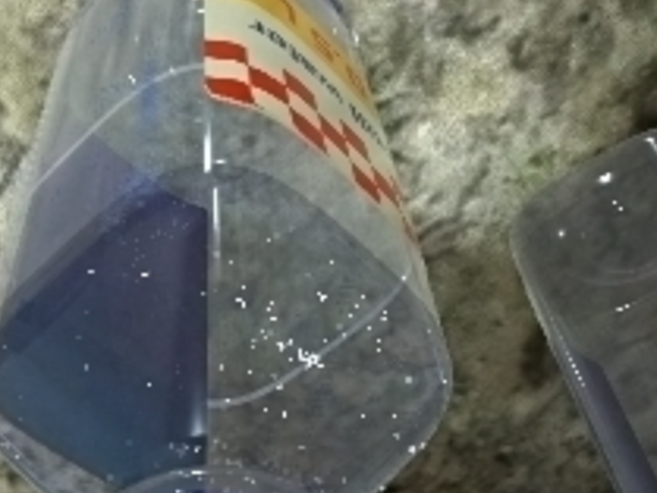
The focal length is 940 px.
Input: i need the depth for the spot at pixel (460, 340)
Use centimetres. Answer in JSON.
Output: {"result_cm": 31.1}
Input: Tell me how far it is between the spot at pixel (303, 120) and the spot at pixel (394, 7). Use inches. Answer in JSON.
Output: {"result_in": 4.2}
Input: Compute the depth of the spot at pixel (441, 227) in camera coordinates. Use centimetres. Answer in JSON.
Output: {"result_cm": 28.5}
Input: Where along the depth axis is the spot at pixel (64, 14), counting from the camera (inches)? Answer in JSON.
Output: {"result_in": 9.3}
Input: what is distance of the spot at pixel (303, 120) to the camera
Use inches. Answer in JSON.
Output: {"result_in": 5.9}
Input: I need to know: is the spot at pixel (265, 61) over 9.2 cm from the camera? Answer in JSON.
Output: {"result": true}
